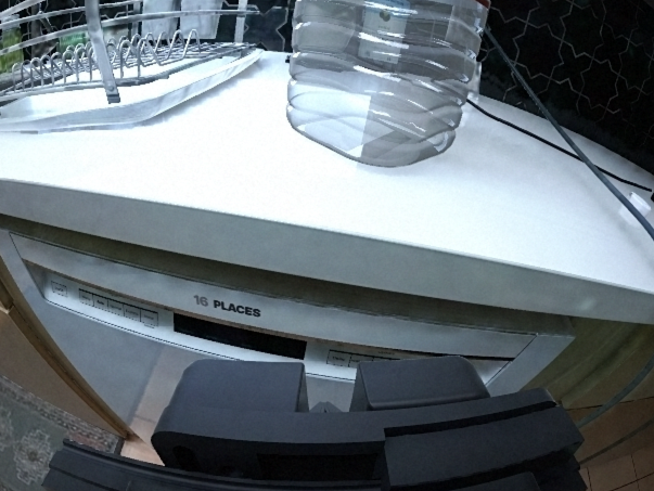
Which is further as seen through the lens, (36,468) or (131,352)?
(36,468)

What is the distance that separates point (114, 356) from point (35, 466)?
0.920m

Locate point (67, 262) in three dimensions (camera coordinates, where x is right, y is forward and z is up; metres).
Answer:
(-0.224, 0.223, -0.015)

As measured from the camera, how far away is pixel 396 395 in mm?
43

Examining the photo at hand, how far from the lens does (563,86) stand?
2.004 ft

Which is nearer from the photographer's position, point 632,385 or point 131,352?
point 632,385

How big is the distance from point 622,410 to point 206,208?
72.4 centimetres

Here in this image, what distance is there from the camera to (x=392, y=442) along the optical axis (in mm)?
36

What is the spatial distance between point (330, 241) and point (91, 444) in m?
1.117

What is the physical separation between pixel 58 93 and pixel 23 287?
0.266m

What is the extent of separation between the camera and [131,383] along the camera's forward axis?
372 millimetres

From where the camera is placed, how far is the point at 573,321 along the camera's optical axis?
255 millimetres

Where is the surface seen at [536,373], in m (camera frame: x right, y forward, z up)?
(0.209, 0.266, -0.127)

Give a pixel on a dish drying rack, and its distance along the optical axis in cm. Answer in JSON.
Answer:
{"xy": [97, 38], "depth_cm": 18.7}

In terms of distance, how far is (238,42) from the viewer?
0.483m

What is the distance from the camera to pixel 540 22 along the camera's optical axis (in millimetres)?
526

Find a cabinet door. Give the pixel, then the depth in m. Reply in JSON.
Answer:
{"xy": [36, 359], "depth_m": 0.435}

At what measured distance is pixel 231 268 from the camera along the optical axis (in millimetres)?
232

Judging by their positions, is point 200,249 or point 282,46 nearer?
point 200,249
